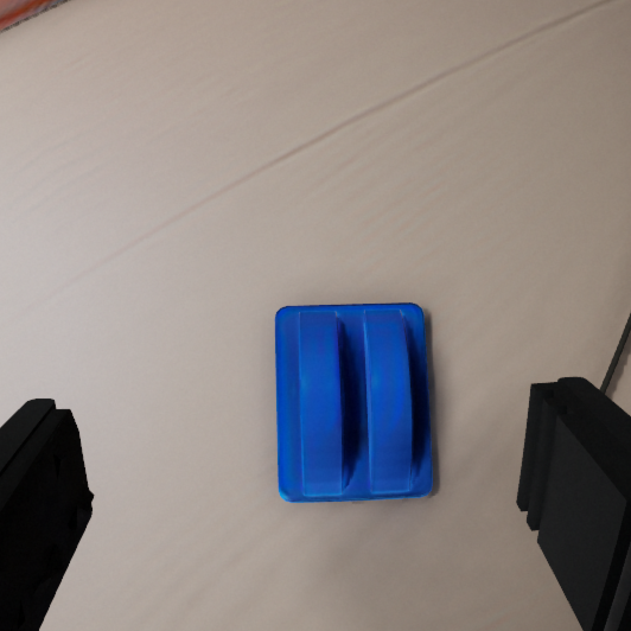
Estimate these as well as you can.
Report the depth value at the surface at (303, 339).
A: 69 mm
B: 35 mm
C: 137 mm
C
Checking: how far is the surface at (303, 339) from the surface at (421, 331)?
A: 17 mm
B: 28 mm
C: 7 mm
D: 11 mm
B
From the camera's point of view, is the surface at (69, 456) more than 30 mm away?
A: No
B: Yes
B
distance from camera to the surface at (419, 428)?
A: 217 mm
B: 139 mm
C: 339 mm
B
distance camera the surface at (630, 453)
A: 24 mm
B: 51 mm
B
